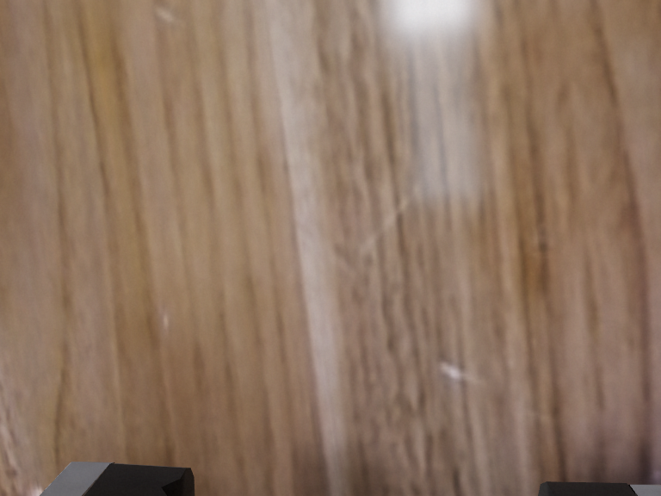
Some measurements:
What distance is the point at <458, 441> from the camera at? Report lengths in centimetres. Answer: approximately 13.5 centimetres
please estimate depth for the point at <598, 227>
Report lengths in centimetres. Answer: approximately 12.1 centimetres
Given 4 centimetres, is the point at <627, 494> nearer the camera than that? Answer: no
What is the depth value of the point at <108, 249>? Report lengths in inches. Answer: approximately 5.9 inches
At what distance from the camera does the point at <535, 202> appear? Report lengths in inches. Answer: approximately 4.9 inches
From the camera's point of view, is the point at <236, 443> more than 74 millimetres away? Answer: yes
